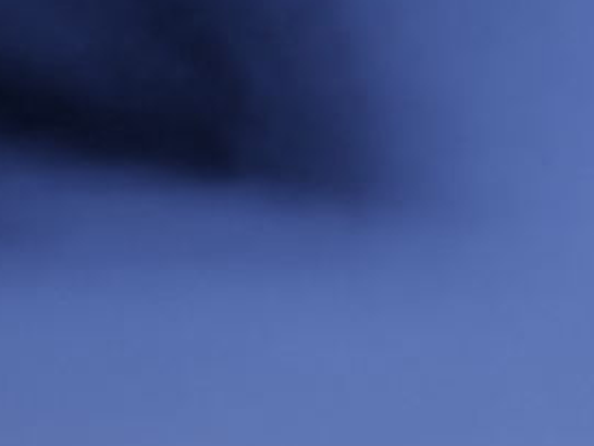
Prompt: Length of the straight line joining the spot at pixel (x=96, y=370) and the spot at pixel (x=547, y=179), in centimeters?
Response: About 6.4 cm.

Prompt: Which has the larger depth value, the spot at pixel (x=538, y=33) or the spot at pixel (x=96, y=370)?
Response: The spot at pixel (x=96, y=370).

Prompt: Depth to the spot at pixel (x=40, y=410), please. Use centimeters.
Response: About 18.6 cm.

